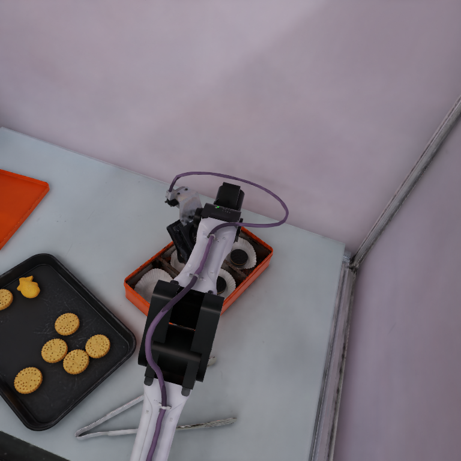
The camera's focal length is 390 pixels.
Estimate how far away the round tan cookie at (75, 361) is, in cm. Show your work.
Actual span ≈ 4.9 cm
Edges: (66, 354), (85, 369)
Apparent span = √((85 − 66)² + (369 − 354)²) = 24 px
Distance = focal length × actual span / apparent span = 390 × 4.9 / 24 = 79.6 cm
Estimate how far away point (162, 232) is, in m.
1.021
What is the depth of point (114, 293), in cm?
88.8
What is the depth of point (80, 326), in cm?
82.6
